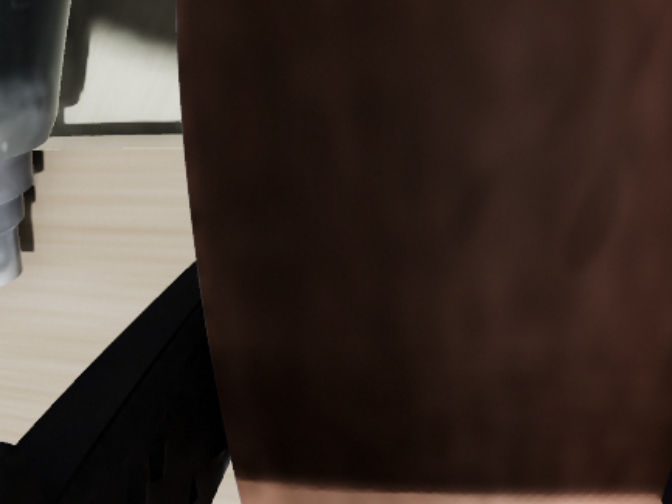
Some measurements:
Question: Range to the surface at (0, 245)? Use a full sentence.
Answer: In camera coordinates, the surface at (0, 245) has a depth of 0.173 metres.

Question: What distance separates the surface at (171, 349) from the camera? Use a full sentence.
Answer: In camera coordinates, the surface at (171, 349) has a depth of 0.052 metres.

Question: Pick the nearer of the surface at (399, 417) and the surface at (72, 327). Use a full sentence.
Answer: In this photo, of the surface at (399, 417) and the surface at (72, 327), the one closer to the camera is the surface at (399, 417).

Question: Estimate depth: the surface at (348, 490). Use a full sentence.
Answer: Relative to the camera, the surface at (348, 490) sits at a depth of 0.056 metres.

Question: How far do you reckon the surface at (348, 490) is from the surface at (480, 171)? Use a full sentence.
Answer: Measured point to point, the surface at (348, 490) and the surface at (480, 171) are 0.031 metres apart.

